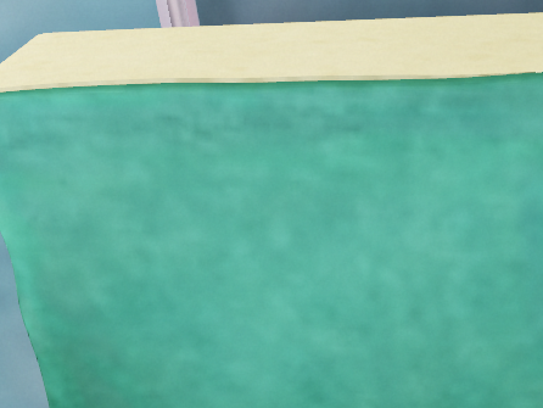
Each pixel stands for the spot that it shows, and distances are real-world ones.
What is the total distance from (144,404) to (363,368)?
26mm

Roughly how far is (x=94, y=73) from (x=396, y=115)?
0.098 ft

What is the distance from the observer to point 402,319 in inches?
2.65

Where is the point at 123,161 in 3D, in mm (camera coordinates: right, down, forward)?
(-14, -4, 63)

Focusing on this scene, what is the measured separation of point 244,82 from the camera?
62mm

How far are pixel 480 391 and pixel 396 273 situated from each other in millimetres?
19

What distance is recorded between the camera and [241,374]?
0.238 ft

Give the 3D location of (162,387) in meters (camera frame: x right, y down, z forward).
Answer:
(-0.012, 0.021, 0.074)

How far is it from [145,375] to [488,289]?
1.55 inches

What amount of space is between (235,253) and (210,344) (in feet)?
0.039

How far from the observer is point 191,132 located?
6.1cm

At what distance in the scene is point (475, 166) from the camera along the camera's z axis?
59 millimetres

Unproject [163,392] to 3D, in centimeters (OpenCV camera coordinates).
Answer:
(-1.2, 2.2, 7.5)

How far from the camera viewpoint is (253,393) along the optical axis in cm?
7.4

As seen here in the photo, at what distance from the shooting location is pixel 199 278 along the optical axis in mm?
68

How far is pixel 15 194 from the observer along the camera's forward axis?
66 millimetres

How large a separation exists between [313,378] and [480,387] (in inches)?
0.75

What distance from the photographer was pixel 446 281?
6.5cm
